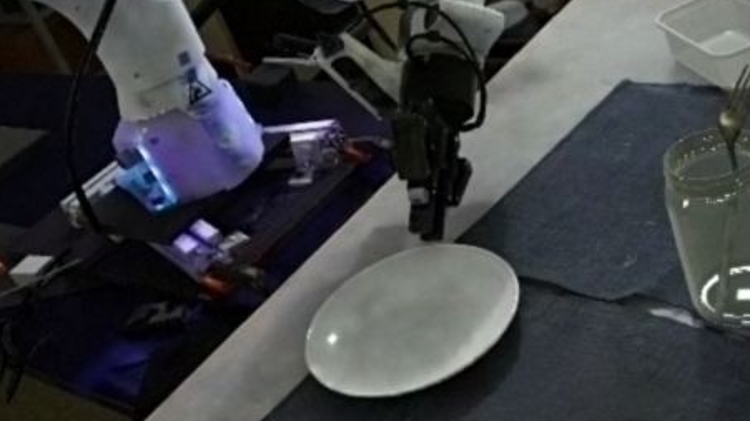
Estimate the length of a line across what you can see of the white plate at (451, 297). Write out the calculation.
Actual size ~ 19.6 cm
Opposite edges: (311, 371), (513, 269)
Size in the image = sqrt((513 - 311)**2 + (371 - 269)**2) = 226 px
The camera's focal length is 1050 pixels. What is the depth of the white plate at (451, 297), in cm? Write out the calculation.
Depth = focal length * actual size / size in the image = 1050 * 19.6 / 226 = 91.1 cm
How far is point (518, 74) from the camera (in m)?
1.297
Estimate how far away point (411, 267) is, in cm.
99.0
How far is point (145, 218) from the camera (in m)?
1.222
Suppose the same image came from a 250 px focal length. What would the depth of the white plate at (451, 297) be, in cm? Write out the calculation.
Depth = focal length * actual size / size in the image = 250 * 19.6 / 226 = 21.7 cm
